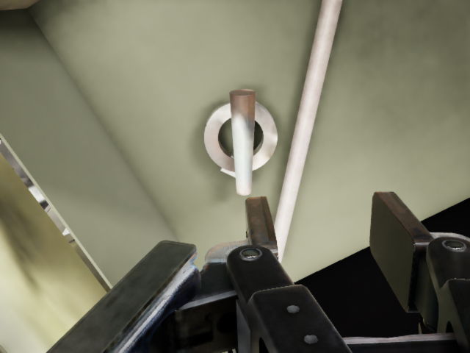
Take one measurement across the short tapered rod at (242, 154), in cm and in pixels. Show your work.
Actual size ≈ 9.5 cm
Endpoints: (242, 89), (242, 195)
Apparent size = 195 − 89 = 106 px
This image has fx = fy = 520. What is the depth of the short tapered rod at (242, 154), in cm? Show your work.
Distance = focal length × actual size ÷ apparent size = 520 × 9.5 ÷ 106 = 46.6 cm
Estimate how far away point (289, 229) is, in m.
0.515
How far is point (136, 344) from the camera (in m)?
0.097
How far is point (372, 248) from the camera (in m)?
0.170
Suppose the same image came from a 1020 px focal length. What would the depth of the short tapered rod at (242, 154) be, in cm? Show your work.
Distance = focal length × actual size ÷ apparent size = 1020 × 9.5 ÷ 106 = 91.4 cm
